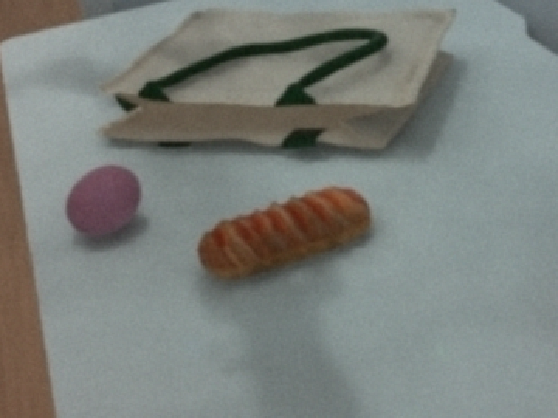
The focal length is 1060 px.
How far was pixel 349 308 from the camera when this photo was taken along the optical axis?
2.575 ft

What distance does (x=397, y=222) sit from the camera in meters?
0.885

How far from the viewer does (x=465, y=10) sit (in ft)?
4.262

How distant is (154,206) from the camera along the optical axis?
38.47 inches

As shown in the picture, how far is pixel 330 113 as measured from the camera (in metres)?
1.078

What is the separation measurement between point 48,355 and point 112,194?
6.90 inches

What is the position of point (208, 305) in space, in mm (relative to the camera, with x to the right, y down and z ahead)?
(-55, 75, 818)

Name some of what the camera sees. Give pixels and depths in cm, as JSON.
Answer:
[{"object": "orange striped bread", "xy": [248, 239], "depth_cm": 83.8}, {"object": "beige handbag", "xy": [265, 54], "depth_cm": 111.2}]

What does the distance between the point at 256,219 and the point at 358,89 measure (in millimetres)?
208

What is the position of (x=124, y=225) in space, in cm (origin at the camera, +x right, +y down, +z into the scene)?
(-13.9, 1.5, 95.4)

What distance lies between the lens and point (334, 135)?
1.015 meters

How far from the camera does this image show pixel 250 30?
1.196 metres

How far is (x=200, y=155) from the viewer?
3.468 feet

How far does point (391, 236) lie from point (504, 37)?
1.407 feet
